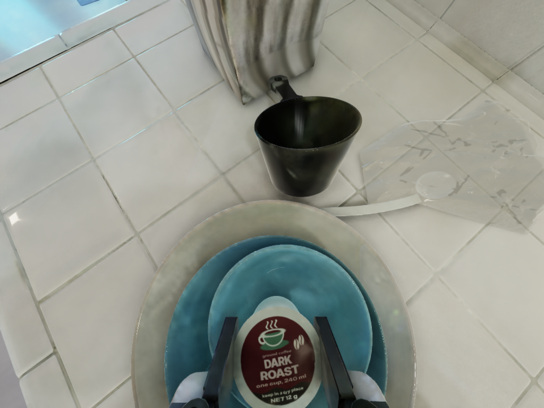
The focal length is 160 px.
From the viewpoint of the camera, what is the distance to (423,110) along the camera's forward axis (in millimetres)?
203

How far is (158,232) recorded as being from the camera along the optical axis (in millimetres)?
174

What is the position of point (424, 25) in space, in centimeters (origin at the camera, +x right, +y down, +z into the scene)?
(22.0, -25.9, 23.2)

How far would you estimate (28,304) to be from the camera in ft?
0.522

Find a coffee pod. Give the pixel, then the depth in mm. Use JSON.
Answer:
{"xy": [277, 333], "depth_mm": 88}

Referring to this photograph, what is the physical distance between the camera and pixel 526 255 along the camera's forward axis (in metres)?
0.166

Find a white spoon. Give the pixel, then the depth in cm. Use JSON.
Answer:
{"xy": [403, 204], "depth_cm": 16.5}

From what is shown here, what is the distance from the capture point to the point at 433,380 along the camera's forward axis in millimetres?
144

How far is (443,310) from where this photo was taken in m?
0.156

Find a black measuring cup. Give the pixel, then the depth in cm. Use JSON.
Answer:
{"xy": [322, 134], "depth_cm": 16.3}

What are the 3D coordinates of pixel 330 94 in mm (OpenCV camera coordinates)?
(77, -143, 209)

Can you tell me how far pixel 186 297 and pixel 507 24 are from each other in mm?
438

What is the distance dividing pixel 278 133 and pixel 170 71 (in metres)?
0.190

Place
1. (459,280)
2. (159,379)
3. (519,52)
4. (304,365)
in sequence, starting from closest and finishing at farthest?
(304,365)
(159,379)
(459,280)
(519,52)

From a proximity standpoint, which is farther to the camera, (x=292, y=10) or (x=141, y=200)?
(x=141, y=200)

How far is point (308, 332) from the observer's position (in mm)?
89

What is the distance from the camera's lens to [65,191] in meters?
0.184

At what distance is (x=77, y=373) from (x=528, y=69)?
58.2cm

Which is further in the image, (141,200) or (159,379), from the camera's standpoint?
(141,200)

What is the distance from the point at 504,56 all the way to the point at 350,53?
0.182 m
